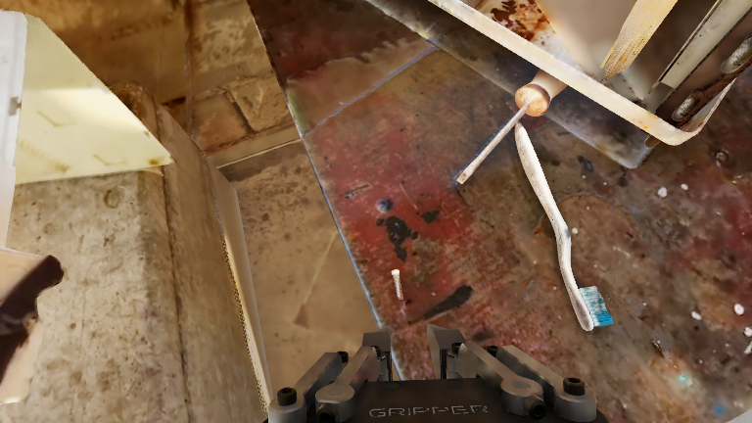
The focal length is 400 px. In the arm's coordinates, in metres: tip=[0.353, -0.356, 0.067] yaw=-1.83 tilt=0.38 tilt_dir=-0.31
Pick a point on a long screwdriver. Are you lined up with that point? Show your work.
Long screwdriver: pixel (535, 105)
Going straight down, the gripper lands at: (401, 336)
Error right in the image ≈ 0.128 m
Error up in the image ≈ 0.188 m
Image right, in the arm's axes = (cos(yaw), sin(yaw)) = (cos(-1.83), sin(-1.83)) = (-0.256, -0.967)
Image up, in the arm's axes = (-sin(yaw), cos(yaw)) = (0.967, -0.256)
Move = error right * image right + error up * image up = 0.128 * (-0.256, -0.967) + 0.188 * (0.967, -0.256) = (0.149, -0.172) m
Target = tip + move = (0.353, -0.356) + (0.149, -0.172) = (0.502, -0.528) m
Distance to move = sqrt(0.149^2 + (-0.172)^2) = 0.228 m
Lined up (within 0.02 m)? 0.228 >= 0.02, so no
